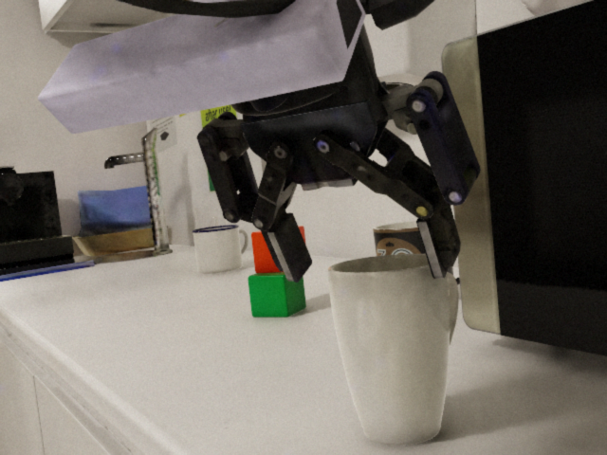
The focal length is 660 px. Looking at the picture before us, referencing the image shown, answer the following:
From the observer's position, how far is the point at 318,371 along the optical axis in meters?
0.545

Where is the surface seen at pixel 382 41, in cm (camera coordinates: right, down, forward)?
(10.5, -24.8, 87.8)

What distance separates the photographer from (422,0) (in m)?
0.191

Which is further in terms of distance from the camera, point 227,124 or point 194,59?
point 227,124

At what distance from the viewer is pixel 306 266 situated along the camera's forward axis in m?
0.402

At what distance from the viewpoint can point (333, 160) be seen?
0.321 meters

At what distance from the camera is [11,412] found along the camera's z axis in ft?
3.737

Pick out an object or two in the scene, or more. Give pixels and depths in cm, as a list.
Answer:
- green cube (269, 294): 77.2 cm
- brown container (124, 244): 190.9 cm
- white mug (409, 348): 36.5 cm
- enamel mug (209, 254): 121.8 cm

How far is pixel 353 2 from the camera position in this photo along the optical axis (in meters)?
0.217

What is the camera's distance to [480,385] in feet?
1.541

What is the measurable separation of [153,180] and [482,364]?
51.71 inches

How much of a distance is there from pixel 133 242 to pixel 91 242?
12.0cm

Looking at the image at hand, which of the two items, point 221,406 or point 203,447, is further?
point 221,406

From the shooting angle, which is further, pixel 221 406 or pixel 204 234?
pixel 204 234

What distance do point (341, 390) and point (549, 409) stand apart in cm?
14.8

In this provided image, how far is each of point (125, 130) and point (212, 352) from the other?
59.23 inches

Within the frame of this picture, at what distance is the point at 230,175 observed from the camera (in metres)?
0.370

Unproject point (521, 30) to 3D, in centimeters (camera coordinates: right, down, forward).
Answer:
(15.7, -14.2, 47.6)
